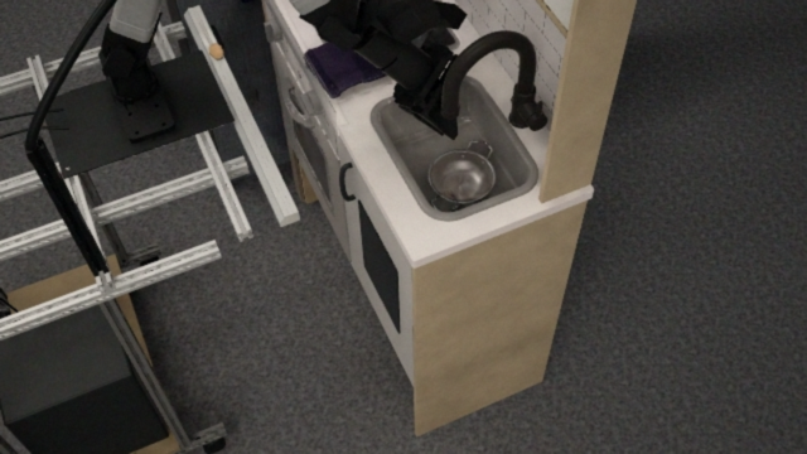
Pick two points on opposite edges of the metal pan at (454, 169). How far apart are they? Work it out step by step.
Real span ≈ 9.9 cm
Opposite edges: (433, 189), (491, 162)
Span in the image = sqrt((491 - 433)^2 + (189 - 162)^2) = 64 px
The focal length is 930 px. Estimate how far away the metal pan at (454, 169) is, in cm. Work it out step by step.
Depth = focal length * real span / span in the image = 930 * 9.9 / 64 = 143.9 cm
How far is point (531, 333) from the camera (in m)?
1.617
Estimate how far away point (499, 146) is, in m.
1.392
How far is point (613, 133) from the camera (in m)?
2.187
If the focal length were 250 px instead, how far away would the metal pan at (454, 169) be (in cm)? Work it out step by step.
Depth = focal length * real span / span in the image = 250 * 9.9 / 64 = 38.7 cm
